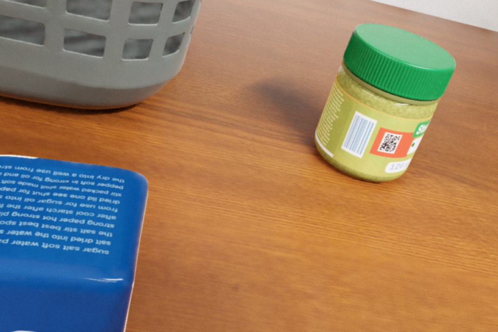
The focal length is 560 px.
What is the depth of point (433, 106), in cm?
34.2
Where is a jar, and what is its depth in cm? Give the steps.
Position in the image: (388, 123)
Edge pixels: (324, 108), (418, 145)
Apparent size = √((418 − 324)² + (145 − 108)²) = 101 px
True size ≈ 6.3 cm
Distance from the camera = focal length × true size ÷ apparent size = 560 × 6.3 ÷ 101 = 34.9 cm
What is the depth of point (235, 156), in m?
0.347
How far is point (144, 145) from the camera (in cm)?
33.2
